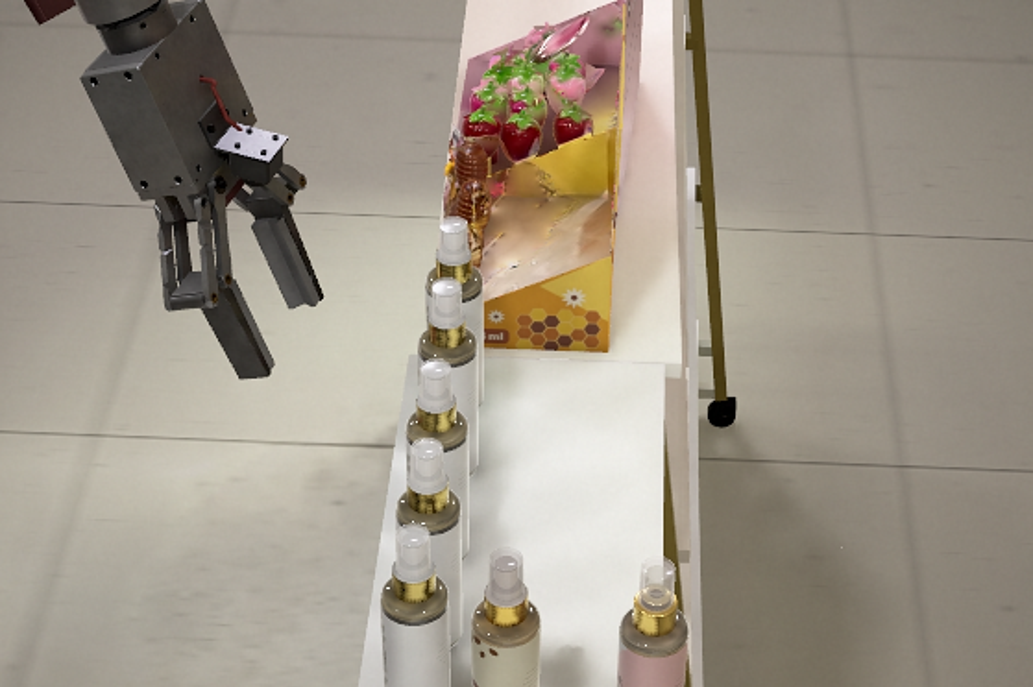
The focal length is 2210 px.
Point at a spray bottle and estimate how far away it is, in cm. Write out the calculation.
Position in the image: (516, 636)
Edge pixels: (471, 661), (539, 661)
Span in the image = 539 - 471 = 68 px
Actual span: about 4.1 cm
Depth = focal length * actual span / span in the image = 2210 * 4.1 / 68 = 133.2 cm
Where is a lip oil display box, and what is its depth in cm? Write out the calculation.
Position in the image: (531, 233)
Edge pixels: (497, 172), (618, 180)
Span in the image = sqrt((618 - 497)^2 + (180 - 172)^2) = 121 px
Actual span: about 10.2 cm
Depth = focal length * actual span / span in the image = 2210 * 10.2 / 121 = 186.3 cm
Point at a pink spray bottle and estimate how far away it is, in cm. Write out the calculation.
Position in the image: (656, 641)
Edge pixels: (617, 664), (685, 669)
Span in the image = sqrt((685 - 617)^2 + (669 - 664)^2) = 68 px
Actual span: about 4.1 cm
Depth = focal length * actual span / span in the image = 2210 * 4.1 / 68 = 133.2 cm
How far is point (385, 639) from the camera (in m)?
1.357
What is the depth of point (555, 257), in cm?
179.1
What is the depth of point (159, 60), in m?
1.201
